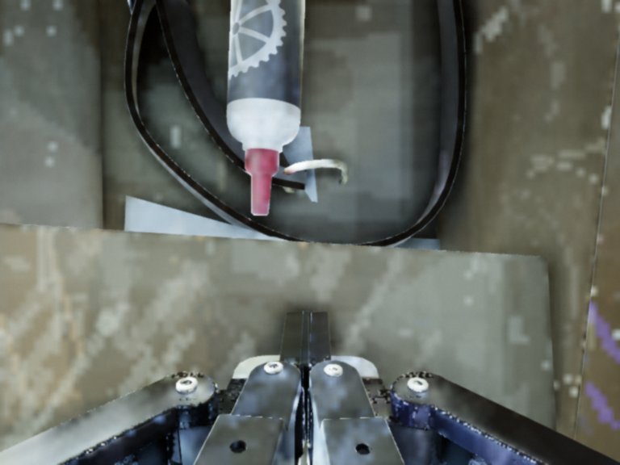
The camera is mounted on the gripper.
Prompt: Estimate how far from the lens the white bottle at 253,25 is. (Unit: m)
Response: Roughly 0.20 m from the viewpoint.

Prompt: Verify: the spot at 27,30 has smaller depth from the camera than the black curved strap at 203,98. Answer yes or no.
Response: yes

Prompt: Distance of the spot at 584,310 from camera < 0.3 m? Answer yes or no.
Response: yes

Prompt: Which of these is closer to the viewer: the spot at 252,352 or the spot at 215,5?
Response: The spot at 252,352, it seems.

